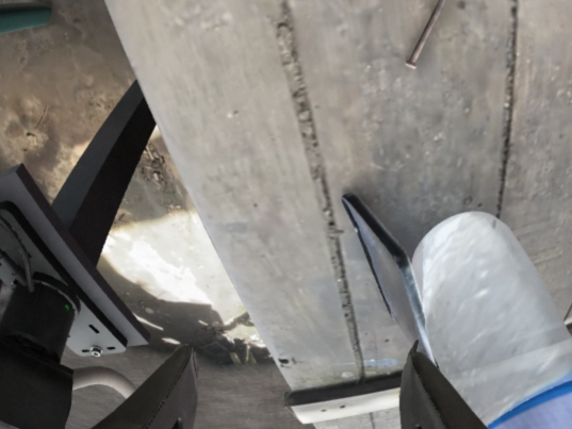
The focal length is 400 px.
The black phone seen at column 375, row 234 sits 23.6 centimetres from the camera.
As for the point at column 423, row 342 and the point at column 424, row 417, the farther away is the point at column 423, row 342.
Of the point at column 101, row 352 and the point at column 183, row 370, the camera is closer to the point at column 183, row 370.
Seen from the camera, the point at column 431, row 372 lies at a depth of 8.5 centimetres.
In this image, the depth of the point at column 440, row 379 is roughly 8.2 centimetres.
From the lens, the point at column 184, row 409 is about 8.7 centimetres away.
